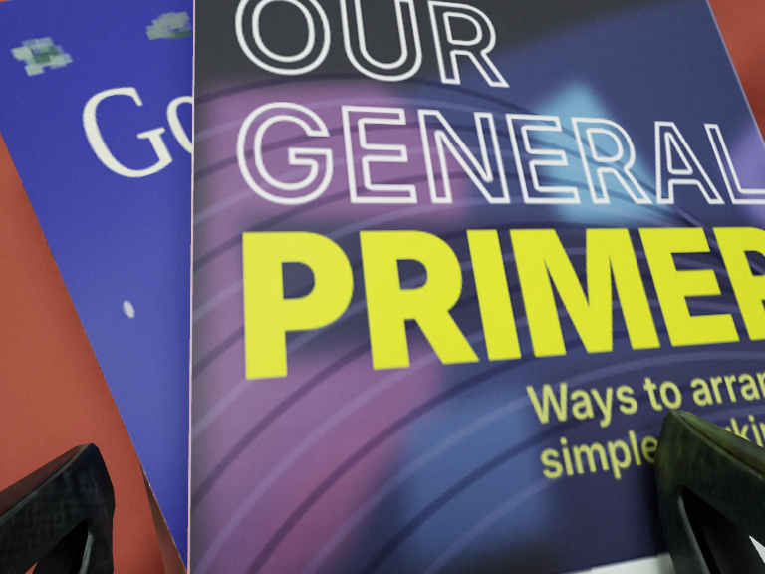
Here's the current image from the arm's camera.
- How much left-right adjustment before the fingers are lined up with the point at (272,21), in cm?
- Left by 2 cm.
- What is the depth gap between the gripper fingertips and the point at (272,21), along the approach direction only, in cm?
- 6 cm.
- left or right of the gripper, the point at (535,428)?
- Right.
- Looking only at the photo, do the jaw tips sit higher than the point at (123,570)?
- Yes.
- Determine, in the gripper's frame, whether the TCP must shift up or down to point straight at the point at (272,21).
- Up.
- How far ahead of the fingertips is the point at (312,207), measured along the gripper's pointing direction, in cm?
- 3 cm.
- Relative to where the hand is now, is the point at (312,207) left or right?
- Left.
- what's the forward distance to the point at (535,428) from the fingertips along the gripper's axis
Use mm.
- 5 mm.
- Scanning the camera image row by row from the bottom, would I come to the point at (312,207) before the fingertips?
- No.
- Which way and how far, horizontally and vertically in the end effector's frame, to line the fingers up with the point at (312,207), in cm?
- Left by 1 cm, up by 4 cm.
